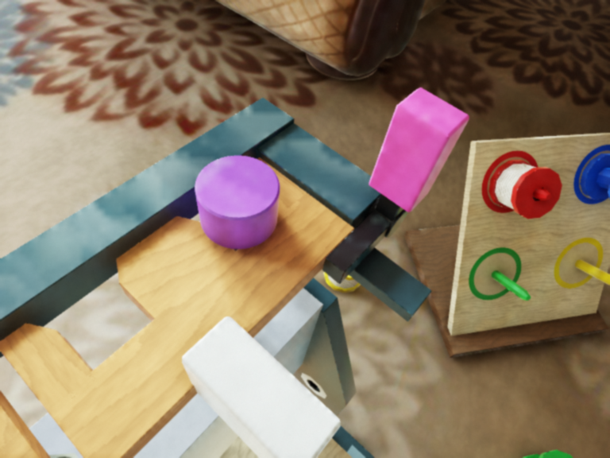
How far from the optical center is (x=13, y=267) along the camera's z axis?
0.110 meters

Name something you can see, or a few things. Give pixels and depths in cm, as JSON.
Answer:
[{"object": "red spool", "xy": [506, 190], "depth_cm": 38.0}, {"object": "purple cylinder", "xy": [233, 192], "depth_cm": 11.6}]

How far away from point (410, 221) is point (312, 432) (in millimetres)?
498

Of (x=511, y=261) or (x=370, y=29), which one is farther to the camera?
(x=370, y=29)

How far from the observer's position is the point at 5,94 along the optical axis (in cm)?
61.0

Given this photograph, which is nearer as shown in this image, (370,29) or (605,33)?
(370,29)

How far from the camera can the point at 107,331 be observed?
0.432 metres

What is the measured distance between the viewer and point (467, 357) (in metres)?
0.458

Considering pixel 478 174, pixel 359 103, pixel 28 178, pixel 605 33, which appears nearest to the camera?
pixel 478 174

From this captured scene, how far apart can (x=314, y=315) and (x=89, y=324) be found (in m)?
0.329

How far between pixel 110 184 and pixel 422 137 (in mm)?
517

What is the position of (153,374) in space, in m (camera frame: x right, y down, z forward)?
(-0.037, 0.036, 0.102)

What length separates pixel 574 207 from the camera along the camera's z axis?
0.431 metres

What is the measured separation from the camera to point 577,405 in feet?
1.448

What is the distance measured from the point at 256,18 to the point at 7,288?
2.202ft

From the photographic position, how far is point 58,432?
165mm

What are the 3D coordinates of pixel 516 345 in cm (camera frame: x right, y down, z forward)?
(23.7, 13.0, 46.5)

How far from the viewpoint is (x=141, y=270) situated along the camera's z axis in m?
0.117
